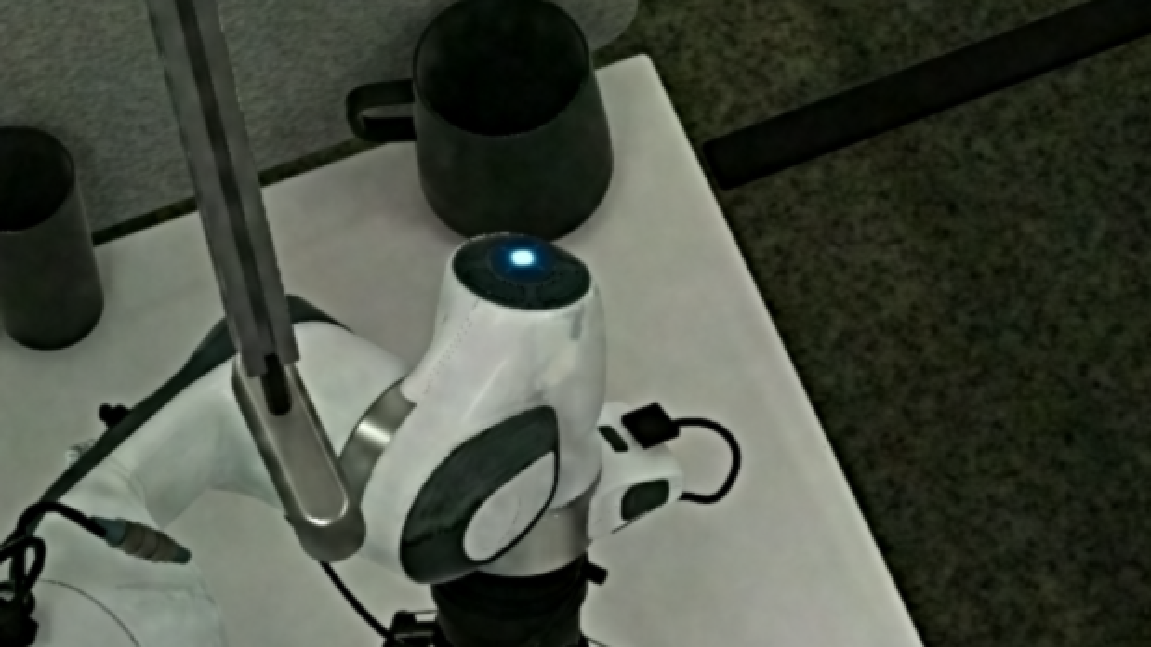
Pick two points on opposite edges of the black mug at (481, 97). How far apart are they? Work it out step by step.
Actual size ≈ 15.5 cm
Endpoints: (423, 31), (588, 219)
Size in the image = √((588 − 423)² + (219 − 31)²) = 250 px
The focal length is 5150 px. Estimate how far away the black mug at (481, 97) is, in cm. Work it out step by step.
Distance = focal length × actual size / size in the image = 5150 × 15.5 / 250 = 319.3 cm
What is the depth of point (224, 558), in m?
3.057
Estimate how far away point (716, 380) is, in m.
3.112
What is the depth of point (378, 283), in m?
3.144
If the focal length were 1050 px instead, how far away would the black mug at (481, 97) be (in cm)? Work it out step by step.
Distance = focal length × actual size / size in the image = 1050 × 15.5 / 250 = 65.1 cm
